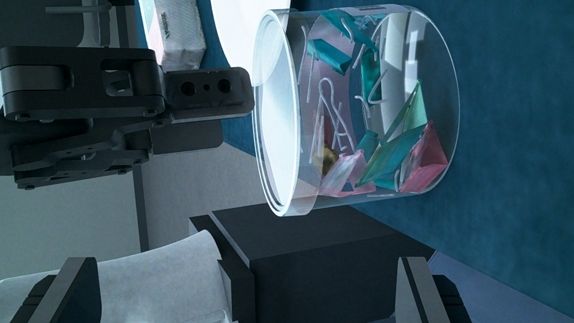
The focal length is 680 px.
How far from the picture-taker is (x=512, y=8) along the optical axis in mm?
273

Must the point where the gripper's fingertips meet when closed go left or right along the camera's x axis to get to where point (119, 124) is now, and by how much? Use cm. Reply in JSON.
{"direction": "left", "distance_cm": 5.8}

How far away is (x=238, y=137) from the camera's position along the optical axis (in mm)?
655

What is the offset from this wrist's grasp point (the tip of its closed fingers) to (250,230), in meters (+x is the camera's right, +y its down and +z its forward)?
(-0.029, 0.043, 0.547)

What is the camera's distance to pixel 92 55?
25.5 cm

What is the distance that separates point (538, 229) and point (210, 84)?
0.487 ft

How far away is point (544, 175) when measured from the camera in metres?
0.27

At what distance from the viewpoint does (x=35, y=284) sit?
0.18 meters

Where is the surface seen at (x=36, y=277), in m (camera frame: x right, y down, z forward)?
(-0.251, 0.115, 0.681)

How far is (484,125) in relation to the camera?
0.983ft

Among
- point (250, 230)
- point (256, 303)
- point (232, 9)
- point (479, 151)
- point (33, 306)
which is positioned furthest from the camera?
point (250, 230)

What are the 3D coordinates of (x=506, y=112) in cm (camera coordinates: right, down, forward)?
(9.2, -2.0, 28.5)

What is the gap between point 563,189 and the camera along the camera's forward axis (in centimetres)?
26.0

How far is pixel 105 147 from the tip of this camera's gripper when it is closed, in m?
0.12

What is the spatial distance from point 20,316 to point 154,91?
0.12 metres

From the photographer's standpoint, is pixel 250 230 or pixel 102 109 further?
pixel 250 230

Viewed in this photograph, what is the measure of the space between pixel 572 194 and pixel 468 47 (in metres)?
0.08

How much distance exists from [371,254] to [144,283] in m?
0.24

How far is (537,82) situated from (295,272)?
0.47 metres

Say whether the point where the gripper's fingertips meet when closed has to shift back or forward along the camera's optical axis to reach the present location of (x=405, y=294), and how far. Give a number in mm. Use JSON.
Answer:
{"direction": "back", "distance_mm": 20}

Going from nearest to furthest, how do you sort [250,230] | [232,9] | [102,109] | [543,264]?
[102,109] < [543,264] < [232,9] < [250,230]

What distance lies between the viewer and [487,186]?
0.30m

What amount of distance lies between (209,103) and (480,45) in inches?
4.71

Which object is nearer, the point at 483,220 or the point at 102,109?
the point at 102,109

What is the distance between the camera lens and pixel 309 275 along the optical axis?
0.71m

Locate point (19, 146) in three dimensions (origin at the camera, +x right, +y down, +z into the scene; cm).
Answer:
(-11.0, -0.6, 28.0)

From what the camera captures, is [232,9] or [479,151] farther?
[232,9]
